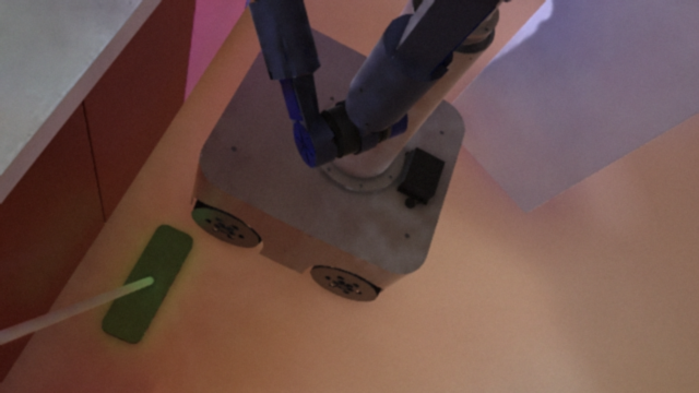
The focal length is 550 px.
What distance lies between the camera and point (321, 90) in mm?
1418

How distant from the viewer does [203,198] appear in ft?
4.316

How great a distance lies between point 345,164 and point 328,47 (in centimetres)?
36.8

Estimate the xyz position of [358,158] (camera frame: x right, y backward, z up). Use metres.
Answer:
(0.021, -1.271, 0.087)

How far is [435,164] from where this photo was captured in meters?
1.396

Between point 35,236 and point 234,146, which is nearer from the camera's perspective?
point 35,236

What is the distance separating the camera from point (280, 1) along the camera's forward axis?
0.621m

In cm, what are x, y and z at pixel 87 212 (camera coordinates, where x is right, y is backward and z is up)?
(-54.8, -115.5, -3.3)

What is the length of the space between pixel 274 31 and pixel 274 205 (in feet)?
2.169

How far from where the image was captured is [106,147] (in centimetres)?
106.8

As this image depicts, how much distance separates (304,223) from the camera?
1260mm

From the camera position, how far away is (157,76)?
1.170 m

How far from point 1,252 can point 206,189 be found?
0.487 m

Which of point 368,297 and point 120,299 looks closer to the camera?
point 120,299

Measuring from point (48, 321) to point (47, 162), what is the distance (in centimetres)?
26.7

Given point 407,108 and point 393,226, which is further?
point 393,226

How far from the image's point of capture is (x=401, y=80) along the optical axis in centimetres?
53.5
